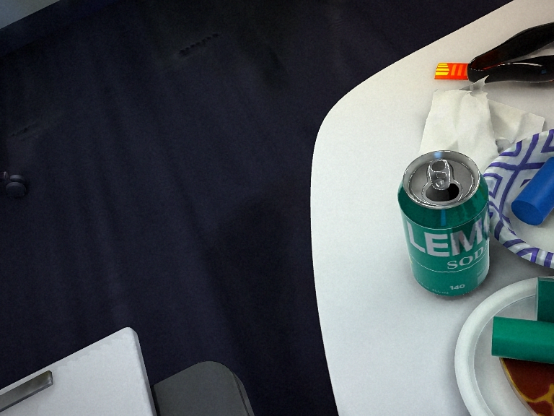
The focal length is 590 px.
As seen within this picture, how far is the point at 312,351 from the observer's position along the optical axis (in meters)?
1.328

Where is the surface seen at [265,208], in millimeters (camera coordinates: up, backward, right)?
(-1, -1627, -33)

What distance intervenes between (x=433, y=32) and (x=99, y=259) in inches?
48.98

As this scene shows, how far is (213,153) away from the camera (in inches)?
71.73

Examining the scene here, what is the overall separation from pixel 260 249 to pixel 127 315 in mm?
386

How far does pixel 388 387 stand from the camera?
0.470 meters

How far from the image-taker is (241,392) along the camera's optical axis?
1.115 feet

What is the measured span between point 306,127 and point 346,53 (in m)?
0.342

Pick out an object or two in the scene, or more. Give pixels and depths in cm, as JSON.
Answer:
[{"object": "green cylinder", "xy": [534, 346], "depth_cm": 41.9}, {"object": "green soda can", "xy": [449, 226], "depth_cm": 42.0}]

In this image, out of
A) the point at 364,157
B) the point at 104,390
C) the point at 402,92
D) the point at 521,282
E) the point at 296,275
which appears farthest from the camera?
the point at 296,275

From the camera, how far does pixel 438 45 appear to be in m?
0.700

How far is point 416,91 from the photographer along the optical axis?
66.4cm

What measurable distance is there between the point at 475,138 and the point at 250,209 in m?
1.107

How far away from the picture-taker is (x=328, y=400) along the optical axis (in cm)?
125.0

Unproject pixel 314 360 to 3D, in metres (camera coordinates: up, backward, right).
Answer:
(-0.339, -1.313, 0.084)

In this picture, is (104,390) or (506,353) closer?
(104,390)

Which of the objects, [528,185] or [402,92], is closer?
[528,185]

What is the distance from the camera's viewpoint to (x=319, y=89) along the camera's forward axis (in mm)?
1869
